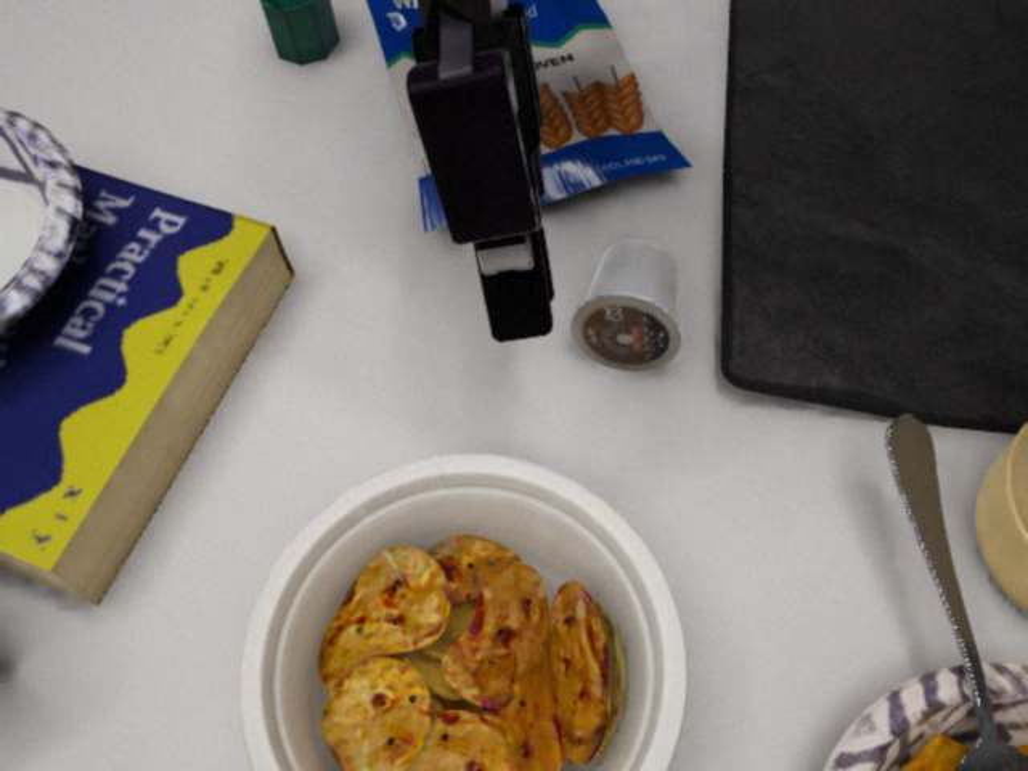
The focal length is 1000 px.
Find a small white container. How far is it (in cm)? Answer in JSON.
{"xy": [633, 299], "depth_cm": 42.8}
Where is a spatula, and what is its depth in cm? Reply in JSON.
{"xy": [911, 444], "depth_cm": 38.0}
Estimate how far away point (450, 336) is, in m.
0.48
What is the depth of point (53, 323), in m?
0.43
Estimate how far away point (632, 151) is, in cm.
50.0
